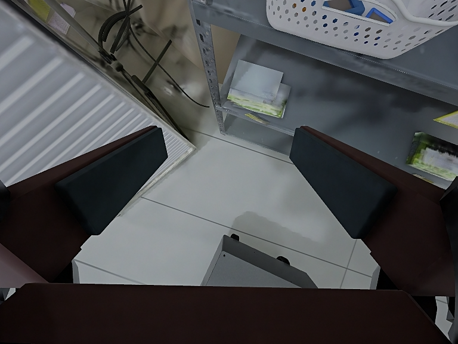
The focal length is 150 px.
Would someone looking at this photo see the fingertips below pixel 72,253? no
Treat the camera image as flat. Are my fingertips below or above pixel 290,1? below
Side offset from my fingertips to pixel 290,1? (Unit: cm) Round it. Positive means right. 8
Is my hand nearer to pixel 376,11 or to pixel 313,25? pixel 313,25
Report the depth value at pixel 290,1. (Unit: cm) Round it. 20
